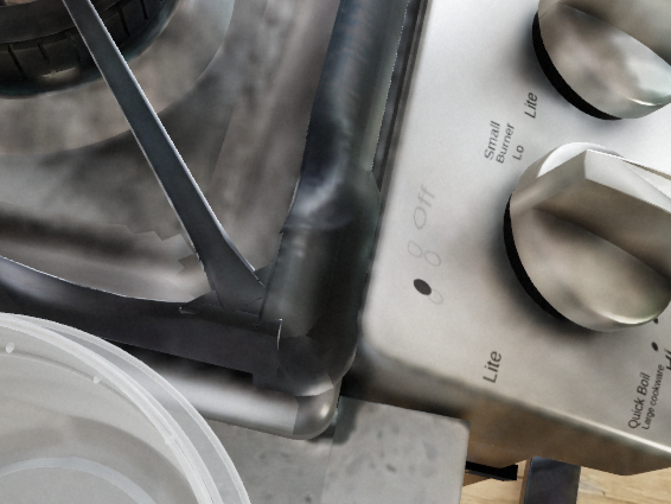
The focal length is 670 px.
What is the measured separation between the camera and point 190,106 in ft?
0.851

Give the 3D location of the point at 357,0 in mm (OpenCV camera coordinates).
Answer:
(6, -67, 183)

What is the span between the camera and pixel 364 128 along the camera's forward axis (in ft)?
0.571

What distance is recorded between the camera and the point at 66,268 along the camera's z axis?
201mm

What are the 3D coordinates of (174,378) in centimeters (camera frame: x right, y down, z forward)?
(-4.2, 3.3, 17.0)

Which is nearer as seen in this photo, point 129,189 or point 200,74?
point 129,189

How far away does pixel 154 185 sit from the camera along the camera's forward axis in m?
0.245

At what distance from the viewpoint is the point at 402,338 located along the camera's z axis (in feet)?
0.535

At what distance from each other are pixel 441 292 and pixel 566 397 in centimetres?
4.4

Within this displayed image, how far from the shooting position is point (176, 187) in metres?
0.157

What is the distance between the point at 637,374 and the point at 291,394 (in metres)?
0.097

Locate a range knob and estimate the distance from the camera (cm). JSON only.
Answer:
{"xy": [627, 14], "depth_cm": 19.9}

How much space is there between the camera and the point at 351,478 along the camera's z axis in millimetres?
176

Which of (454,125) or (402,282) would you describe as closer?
(402,282)

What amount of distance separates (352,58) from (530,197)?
5.7cm

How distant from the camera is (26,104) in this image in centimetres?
24.3

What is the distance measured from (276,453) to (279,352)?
41mm

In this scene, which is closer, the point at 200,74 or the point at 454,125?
the point at 454,125
